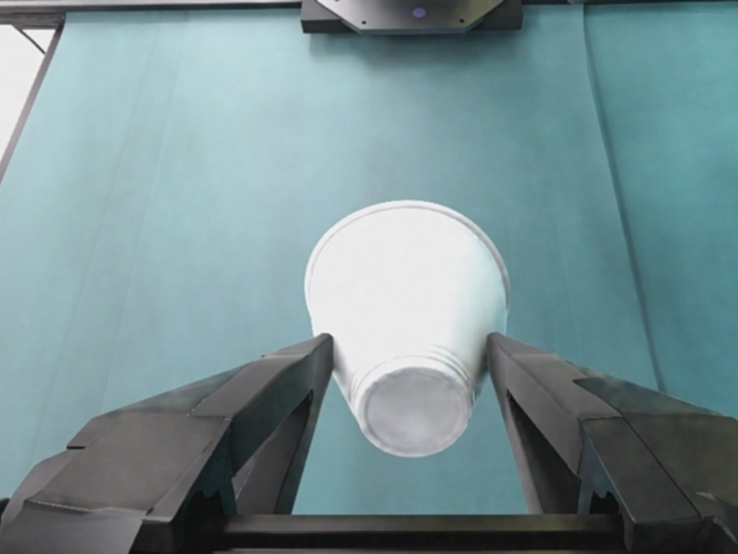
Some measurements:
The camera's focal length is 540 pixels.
**Question:** How much distance separates the camera from the spot at [135, 60]? Answer in centimeters. A rough figure will do.
**Answer:** roughly 48 centimetres

**Question:** So how far is the spot at [108, 431] from the white cup @ [419, 382]? Answer in centimeters. A rough figure will do.
**Answer:** roughly 8 centimetres

**Question:** From this vantage point, how far off is the white cup @ [419, 382]? Answer in centimeters. A rough figure will do.
**Answer:** roughly 14 centimetres

**Question:** Tell me the distance between the spot at [326, 307] and the spot at [273, 13]. Answer in centimeters. A rough figure will do.
**Answer:** roughly 40 centimetres

**Question:** Going by depth from the camera, is the spot at [273, 13] the nearer one relative to the spot at [163, 457]? Write 1 for yes and 0 for no.
**Answer:** 0

**Question:** is the spot at [326, 307] further away than 7 centimetres from cam
Write 1 for yes and 0 for no.
**Answer:** 1

**Question:** What's the distance from my viewpoint to the spot at [108, 431]? Answer in centimeters. A rough figure will do.
**Answer:** roughly 9 centimetres

